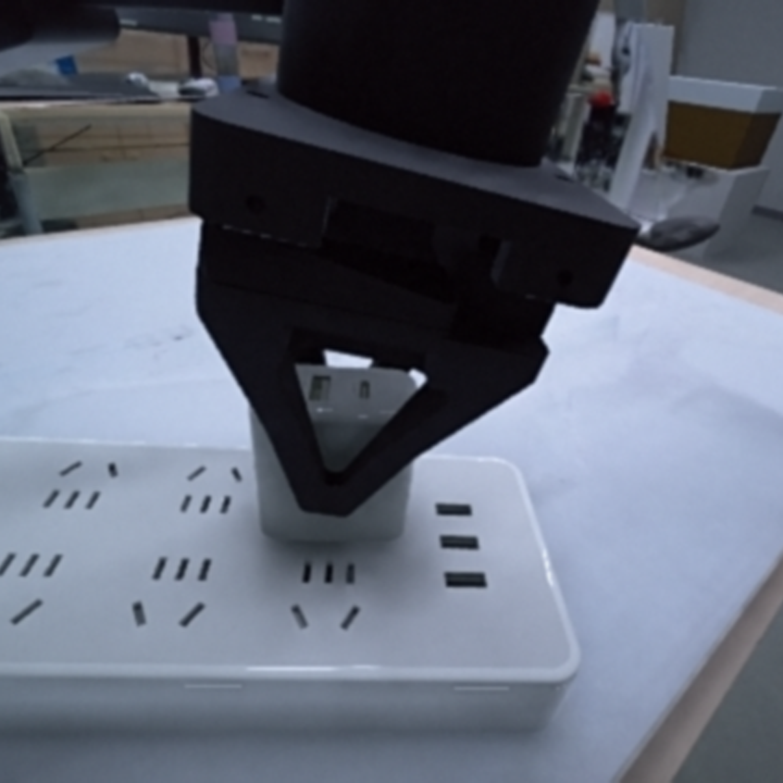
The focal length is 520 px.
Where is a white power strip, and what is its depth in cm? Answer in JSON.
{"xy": [107, 579], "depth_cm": 14.6}
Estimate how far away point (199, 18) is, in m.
1.53
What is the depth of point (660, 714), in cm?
15.8
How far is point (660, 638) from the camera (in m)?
0.18
